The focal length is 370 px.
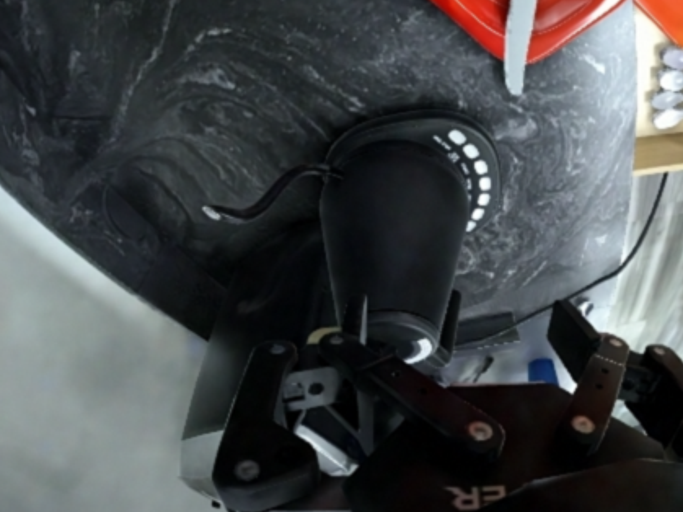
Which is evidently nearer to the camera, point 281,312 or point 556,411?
point 556,411

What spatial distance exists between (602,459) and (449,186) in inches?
10.28

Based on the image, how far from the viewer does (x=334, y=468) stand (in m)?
0.283

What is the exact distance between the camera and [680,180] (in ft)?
3.601

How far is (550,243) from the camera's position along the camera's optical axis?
42.2 centimetres

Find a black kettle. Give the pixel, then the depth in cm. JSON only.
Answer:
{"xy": [398, 242], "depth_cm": 26.0}

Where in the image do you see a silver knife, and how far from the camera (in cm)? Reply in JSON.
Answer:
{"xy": [514, 59], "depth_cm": 24.6}

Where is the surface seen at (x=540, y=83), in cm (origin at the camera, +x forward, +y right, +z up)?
(27.2, 16.9, 16.3)

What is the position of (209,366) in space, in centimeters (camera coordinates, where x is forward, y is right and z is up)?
(40.5, -16.1, -12.4)

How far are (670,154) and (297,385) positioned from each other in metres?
0.578

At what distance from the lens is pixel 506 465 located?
0.063 meters

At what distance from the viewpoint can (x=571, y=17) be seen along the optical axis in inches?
8.11

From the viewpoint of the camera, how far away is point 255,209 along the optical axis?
0.222 meters

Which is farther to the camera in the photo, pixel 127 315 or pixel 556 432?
pixel 127 315

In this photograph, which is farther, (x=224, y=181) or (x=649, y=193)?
(x=649, y=193)

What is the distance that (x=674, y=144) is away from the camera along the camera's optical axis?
0.369 m

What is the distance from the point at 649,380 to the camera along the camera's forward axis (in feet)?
0.299

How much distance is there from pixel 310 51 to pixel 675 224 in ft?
6.373

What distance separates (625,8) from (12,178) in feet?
2.030
